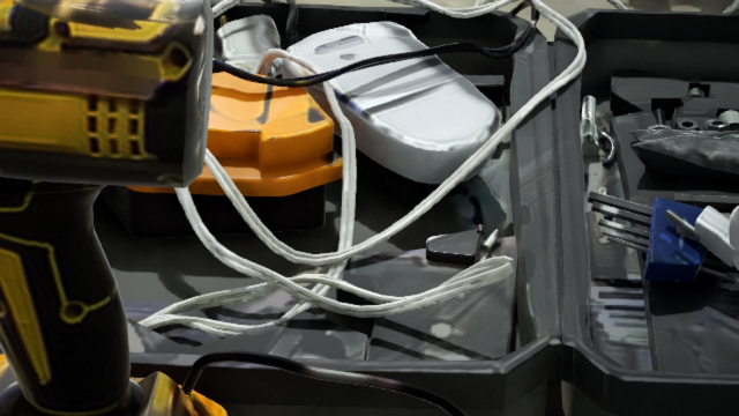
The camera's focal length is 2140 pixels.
[INFO] depth offset point (601,140) relative to point (713,349) (inches): 6.5
[INFO] the black cord at (502,52) z-depth (inches): 40.7
[INFO] measured distance point (221,183) to the black cord at (502,52) (inches): 7.4
[INFO] the white cord at (468,281) camera distance (inches): 33.9
[INFO] distant one of the white cable at (256,222), point (482,23): point (482,23)
[INFO] Euclidean distance the white cylinder at (707,230) to the white cable at (256,222) (inches): 7.5
